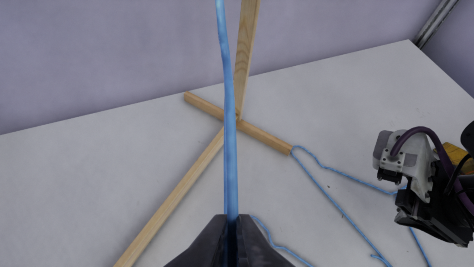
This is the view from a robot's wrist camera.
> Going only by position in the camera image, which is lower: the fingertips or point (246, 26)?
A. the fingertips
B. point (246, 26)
A
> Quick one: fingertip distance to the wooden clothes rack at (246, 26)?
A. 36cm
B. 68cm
A
